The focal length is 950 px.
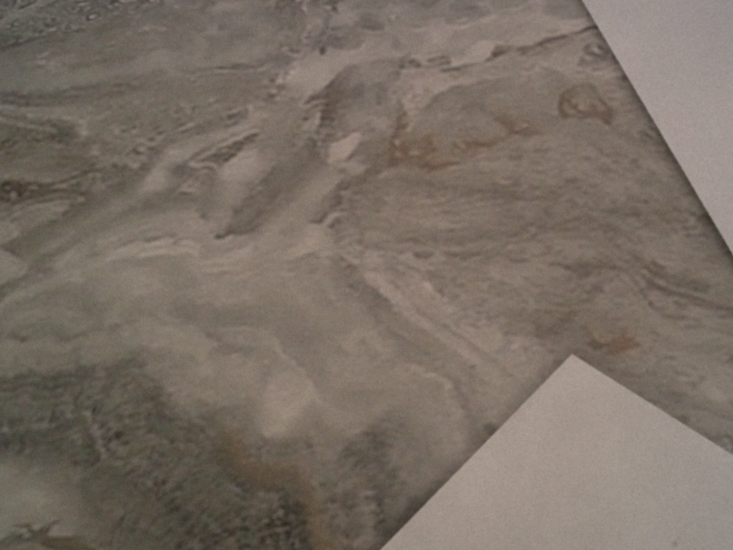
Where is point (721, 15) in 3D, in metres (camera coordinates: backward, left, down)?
(-0.250, -0.094, -0.069)

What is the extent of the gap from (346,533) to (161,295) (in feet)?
0.237

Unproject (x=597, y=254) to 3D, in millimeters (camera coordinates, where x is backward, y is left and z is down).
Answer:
(-203, -50, -4)

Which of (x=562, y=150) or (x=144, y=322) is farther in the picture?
(x=562, y=150)

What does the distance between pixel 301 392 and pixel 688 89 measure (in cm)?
12.3

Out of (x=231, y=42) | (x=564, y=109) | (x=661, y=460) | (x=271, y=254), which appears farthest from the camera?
(x=231, y=42)

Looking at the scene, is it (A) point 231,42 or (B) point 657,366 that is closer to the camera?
(B) point 657,366

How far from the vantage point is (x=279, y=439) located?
181mm

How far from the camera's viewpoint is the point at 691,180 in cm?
21.1

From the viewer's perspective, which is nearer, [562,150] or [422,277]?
[422,277]

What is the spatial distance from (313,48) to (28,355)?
4.54 inches

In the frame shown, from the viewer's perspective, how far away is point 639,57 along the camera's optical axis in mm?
242

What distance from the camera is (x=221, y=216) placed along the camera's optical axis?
22.4 centimetres

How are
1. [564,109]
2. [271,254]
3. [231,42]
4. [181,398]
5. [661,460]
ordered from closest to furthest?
[661,460] → [181,398] → [271,254] → [564,109] → [231,42]

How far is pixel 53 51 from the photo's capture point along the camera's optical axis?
0.279 metres

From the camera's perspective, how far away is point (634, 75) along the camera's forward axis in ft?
0.780

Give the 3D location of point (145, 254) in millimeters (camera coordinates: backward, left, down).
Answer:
(-219, 50, -5)

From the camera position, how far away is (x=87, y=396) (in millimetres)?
194

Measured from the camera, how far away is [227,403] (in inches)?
7.42

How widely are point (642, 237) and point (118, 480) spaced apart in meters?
0.118

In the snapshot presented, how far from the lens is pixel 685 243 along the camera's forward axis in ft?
0.662

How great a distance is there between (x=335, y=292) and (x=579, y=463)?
0.213 ft

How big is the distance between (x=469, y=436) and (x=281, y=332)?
0.047 meters
